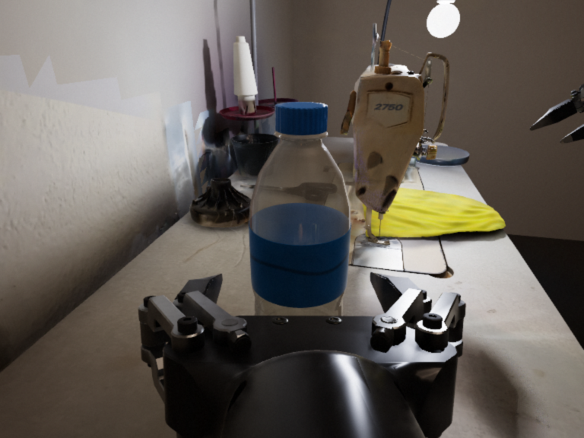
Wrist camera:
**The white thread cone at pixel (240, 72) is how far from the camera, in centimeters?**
81.8

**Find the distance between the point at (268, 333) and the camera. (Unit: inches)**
5.1

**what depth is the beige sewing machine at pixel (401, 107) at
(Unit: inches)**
17.8

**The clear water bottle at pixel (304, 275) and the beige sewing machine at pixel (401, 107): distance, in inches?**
12.0

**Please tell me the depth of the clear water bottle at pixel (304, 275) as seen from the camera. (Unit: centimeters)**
22.4

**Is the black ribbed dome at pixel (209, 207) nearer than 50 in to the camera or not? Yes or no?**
Yes

